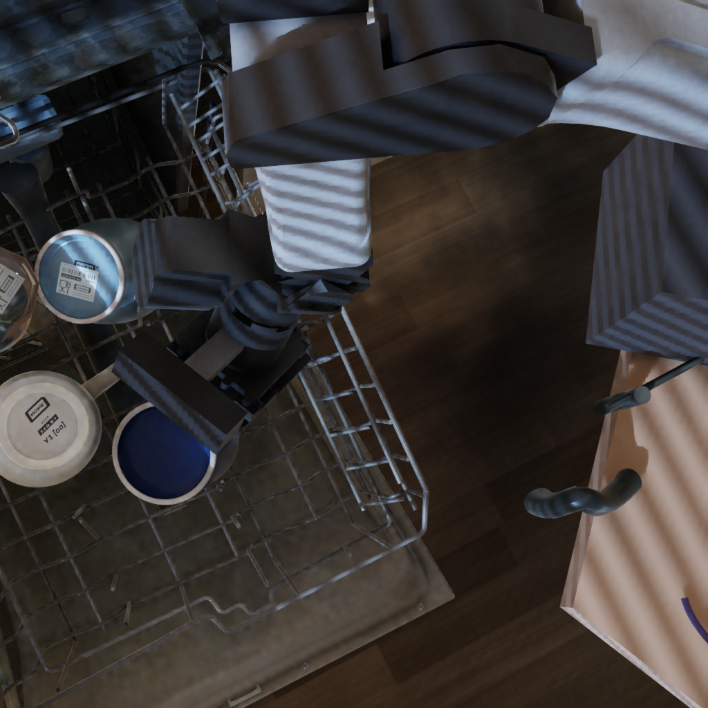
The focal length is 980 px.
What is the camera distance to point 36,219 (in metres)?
0.865

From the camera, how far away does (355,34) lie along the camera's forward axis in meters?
0.348

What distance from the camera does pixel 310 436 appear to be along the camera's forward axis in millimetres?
921

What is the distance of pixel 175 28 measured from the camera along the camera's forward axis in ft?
2.245

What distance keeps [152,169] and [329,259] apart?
39.5cm

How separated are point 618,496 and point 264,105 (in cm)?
42.4

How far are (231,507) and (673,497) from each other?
0.491 meters

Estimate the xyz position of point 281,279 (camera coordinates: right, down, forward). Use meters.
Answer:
(-0.044, -0.045, 0.593)

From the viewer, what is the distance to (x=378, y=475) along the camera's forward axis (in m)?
1.040

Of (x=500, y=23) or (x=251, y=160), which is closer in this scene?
(x=500, y=23)

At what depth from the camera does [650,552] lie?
0.700 m

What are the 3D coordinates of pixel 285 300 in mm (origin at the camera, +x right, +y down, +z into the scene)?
(-43, -33, 613)

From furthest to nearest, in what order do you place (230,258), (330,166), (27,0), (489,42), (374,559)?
(374,559), (27,0), (230,258), (330,166), (489,42)

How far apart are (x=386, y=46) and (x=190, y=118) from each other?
577mm

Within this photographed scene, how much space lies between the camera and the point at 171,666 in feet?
2.999

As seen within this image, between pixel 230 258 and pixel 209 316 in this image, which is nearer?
pixel 230 258

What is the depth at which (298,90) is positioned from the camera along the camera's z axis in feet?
1.164

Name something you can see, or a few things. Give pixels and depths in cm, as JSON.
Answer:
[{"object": "white mug", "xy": [55, 431], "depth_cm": 77.9}, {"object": "dishwasher rack", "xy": [75, 687], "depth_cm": 72.0}]
